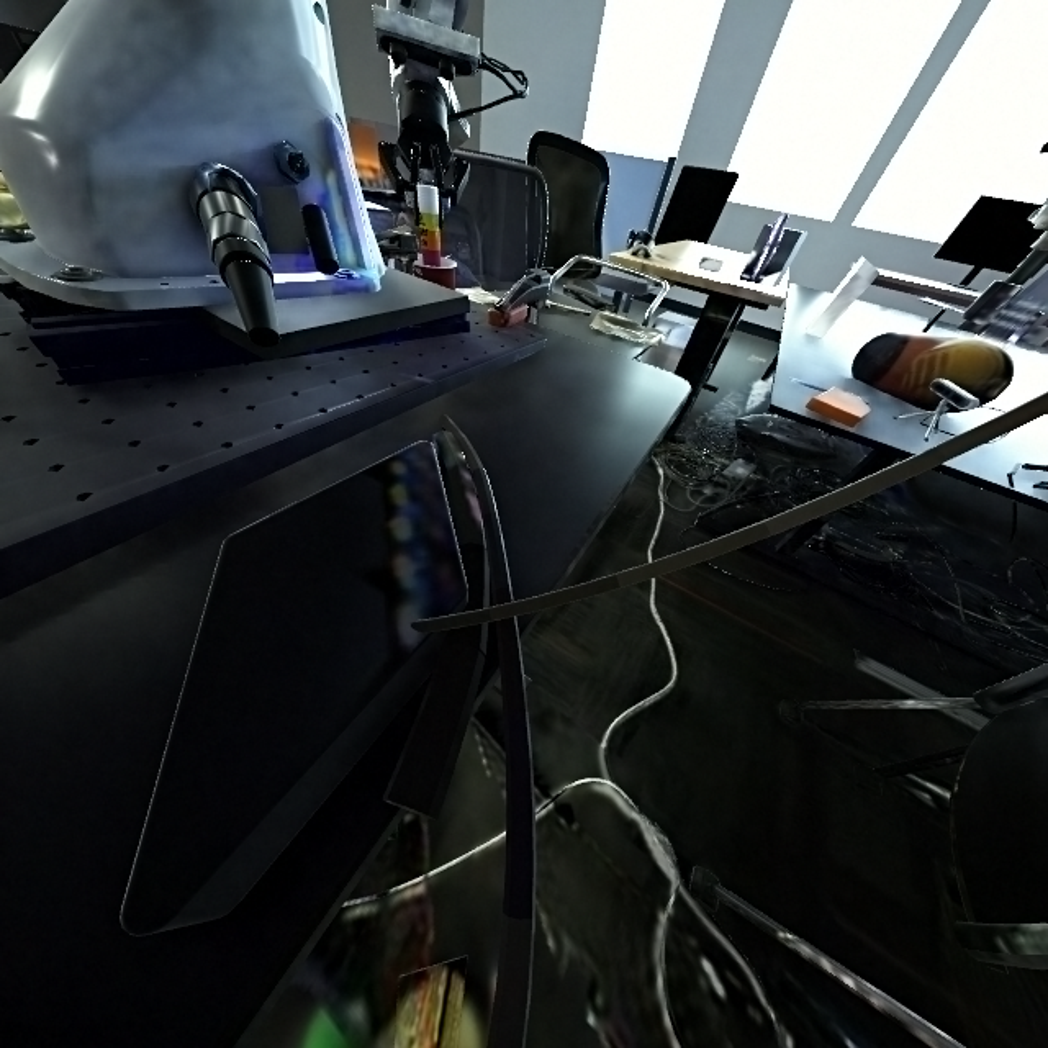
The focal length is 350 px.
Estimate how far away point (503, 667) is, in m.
0.102
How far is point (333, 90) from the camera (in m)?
0.216
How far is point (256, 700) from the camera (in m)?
0.084
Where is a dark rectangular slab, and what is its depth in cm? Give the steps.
Location: (303, 655)
Edges: (200, 622), (361, 756)
Size in pixels = sqrt((361 - 200)**2 + (756 - 622)**2) = 209 px
True size ~ 5.7 cm
Distance = focal length * true size / size in pixels = 350 * 5.7 / 209 = 9.5 cm
